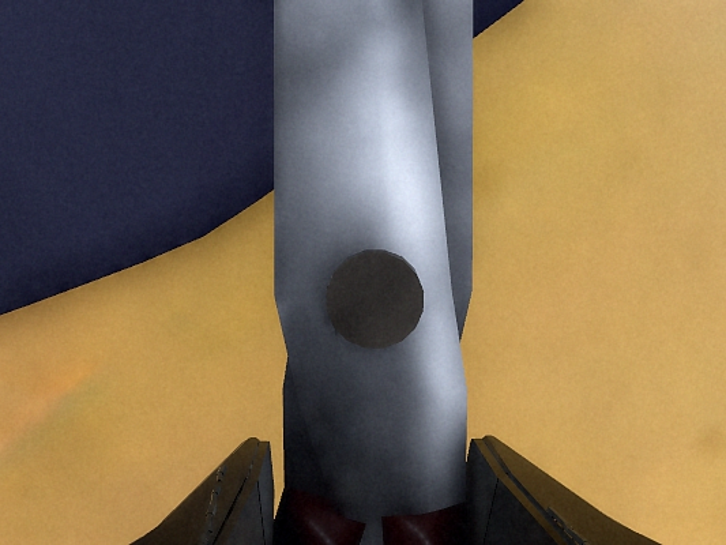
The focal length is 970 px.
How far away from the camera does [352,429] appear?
0.112 metres

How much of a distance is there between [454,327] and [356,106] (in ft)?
0.092

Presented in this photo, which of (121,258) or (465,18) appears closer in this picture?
(465,18)

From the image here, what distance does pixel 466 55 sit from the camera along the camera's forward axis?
0.360ft

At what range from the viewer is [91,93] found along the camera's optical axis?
0.164m

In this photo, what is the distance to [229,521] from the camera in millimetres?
83

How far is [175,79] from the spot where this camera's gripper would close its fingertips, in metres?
0.078

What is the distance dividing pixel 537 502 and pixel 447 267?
0.034 meters

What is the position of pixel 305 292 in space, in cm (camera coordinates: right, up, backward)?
(-0.6, -0.2, -11.0)

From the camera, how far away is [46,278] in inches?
6.78

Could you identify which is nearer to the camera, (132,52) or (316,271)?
(316,271)

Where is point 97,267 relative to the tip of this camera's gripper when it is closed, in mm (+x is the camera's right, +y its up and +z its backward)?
(-48, 19, -57)

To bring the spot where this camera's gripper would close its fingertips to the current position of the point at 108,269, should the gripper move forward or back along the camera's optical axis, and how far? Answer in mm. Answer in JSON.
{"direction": "forward", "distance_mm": 57}

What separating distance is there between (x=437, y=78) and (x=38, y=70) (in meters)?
0.084

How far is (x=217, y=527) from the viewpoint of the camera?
79 millimetres

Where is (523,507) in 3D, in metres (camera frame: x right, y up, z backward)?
(0.014, -0.021, -0.087)

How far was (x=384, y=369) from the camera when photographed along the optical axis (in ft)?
0.365

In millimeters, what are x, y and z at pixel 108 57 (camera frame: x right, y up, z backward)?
(-43, 36, -163)

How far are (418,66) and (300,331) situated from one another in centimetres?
3.3

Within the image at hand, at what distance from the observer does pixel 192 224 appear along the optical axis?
170 mm

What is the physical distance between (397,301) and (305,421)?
0.061 feet

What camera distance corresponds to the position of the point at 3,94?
0.164m

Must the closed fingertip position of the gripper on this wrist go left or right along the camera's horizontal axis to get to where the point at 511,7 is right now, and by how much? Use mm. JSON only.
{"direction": "right", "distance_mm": 24}

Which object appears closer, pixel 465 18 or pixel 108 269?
pixel 465 18
